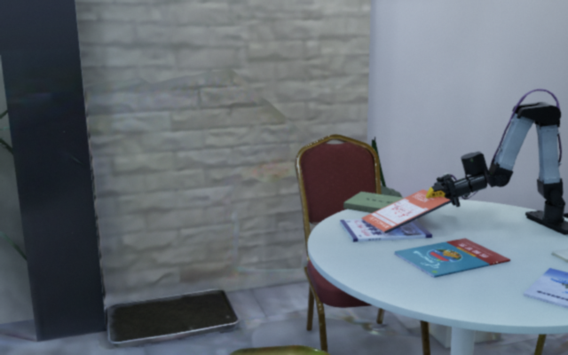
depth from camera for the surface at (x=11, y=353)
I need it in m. about 2.64 meters
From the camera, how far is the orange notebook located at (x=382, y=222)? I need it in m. about 1.97 meters
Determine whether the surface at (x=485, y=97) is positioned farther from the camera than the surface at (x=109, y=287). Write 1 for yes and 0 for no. 1
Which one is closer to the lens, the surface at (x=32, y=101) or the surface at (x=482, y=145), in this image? the surface at (x=32, y=101)
